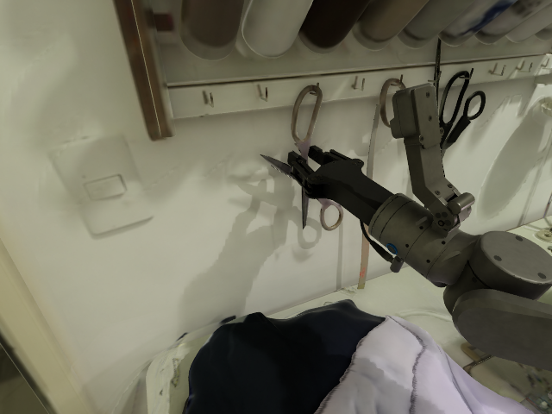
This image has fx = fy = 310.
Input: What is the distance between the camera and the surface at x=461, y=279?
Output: 271 mm
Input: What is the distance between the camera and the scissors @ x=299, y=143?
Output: 416 mm
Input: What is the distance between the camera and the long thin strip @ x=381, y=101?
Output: 439 mm
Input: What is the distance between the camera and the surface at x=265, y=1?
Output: 264 mm
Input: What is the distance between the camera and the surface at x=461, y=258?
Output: 269 mm
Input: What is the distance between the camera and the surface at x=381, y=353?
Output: 404 mm
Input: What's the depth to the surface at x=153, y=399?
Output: 446 mm
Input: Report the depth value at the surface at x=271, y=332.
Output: 453 mm
